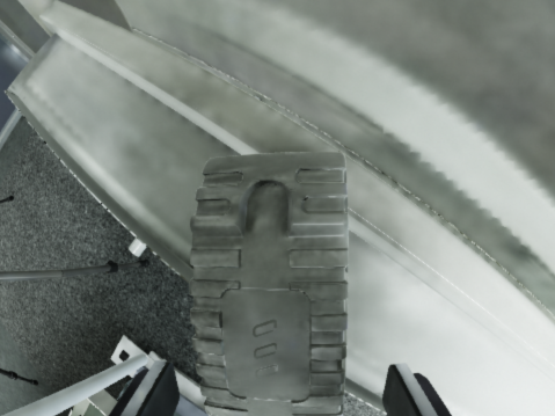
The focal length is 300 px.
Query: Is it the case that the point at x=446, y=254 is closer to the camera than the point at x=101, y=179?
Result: yes
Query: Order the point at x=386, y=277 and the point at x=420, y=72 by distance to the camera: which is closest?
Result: point at x=386, y=277
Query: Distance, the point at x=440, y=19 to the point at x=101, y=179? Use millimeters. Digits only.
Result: 387
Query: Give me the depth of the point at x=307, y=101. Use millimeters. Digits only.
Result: 680
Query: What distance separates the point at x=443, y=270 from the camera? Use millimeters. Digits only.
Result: 132
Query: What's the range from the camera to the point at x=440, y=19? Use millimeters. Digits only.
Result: 275
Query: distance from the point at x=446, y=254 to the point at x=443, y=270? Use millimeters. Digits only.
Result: 8
